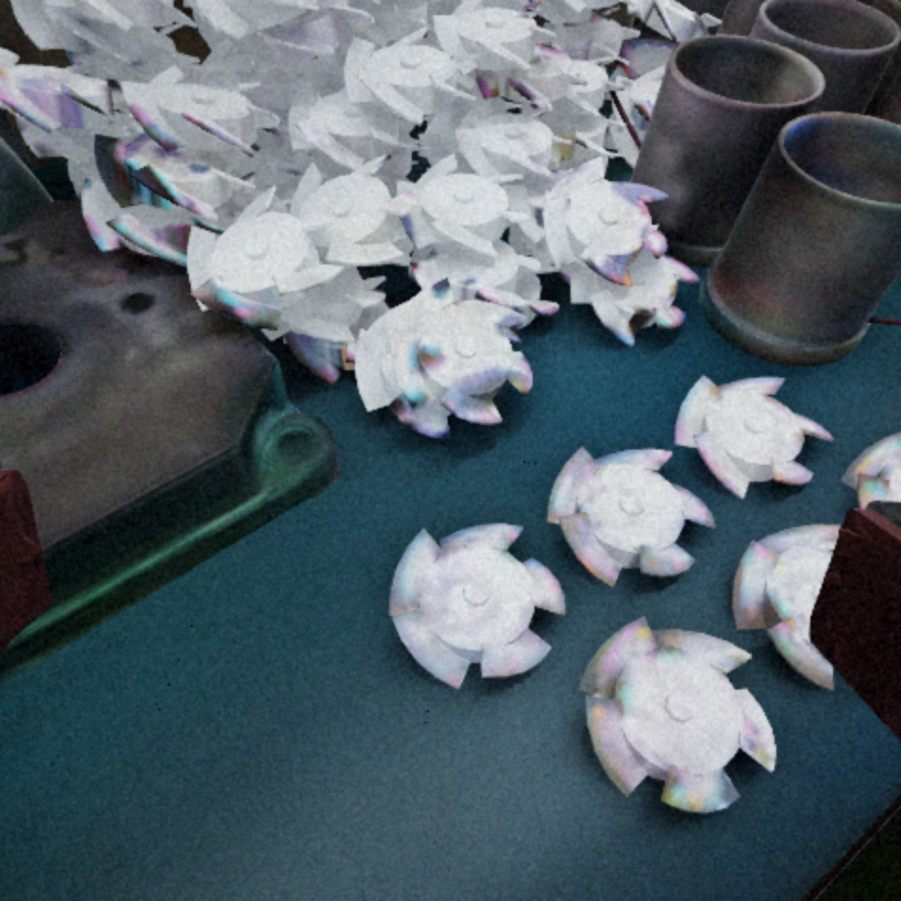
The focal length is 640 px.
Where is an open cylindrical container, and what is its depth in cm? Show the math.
Location: (847, 248)
Opposite edges: (804, 115), (851, 350)
Apparent size = sqrt((851 - 804)**2 + (350 - 115)**2) = 240 px
True size ~ 8.3 cm
Distance from the camera = focal length * true size / apparent size = 640 * 8.3 / 240 = 22.1 cm
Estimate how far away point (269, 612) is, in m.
0.180
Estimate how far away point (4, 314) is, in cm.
19.7
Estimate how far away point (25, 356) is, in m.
0.205
